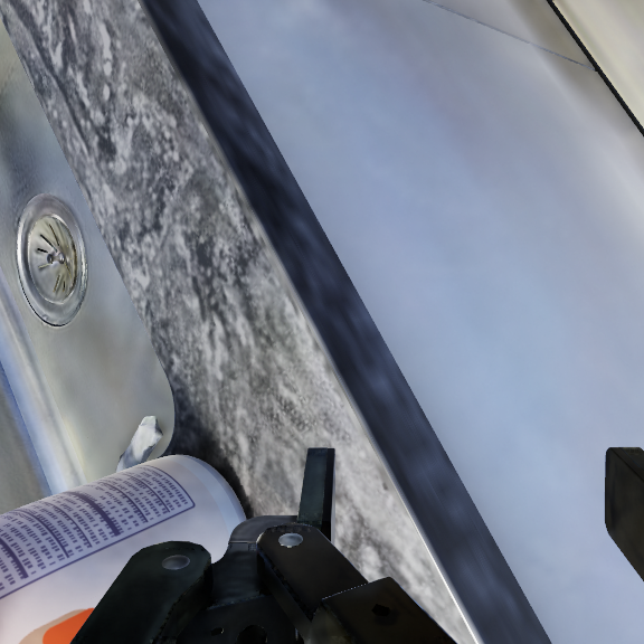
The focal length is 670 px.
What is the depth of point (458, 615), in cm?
22.4
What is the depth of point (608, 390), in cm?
42.4
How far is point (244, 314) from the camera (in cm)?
26.9
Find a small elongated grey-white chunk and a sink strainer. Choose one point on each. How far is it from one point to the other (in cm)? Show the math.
Small elongated grey-white chunk: at (149, 428), depth ≈ 55.6 cm
Sink strainer: at (60, 270), depth ≈ 64.8 cm
Gap in the image plane ≈ 17.7 cm
Depth gap = 64.8 - 55.6 = 9.2 cm
Total distance = sqrt(gap in the image plane^2 + depth gap^2) = sqrt(17.7^2 + 9.2^2) = 19.9 cm
